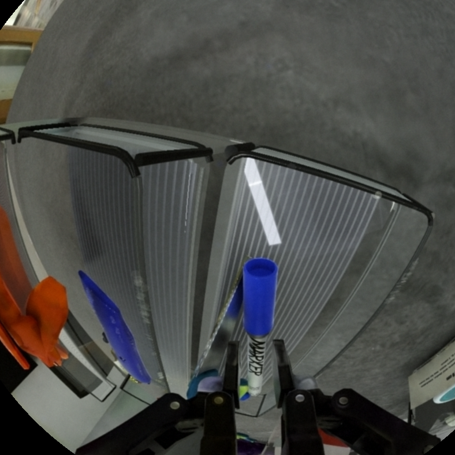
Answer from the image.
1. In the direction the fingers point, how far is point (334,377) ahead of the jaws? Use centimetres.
2.3 centimetres
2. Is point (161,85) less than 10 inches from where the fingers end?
yes
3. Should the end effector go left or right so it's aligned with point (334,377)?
right
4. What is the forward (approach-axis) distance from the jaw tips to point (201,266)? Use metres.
0.025 metres
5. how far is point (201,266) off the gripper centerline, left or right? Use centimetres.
3.5 centimetres to the left
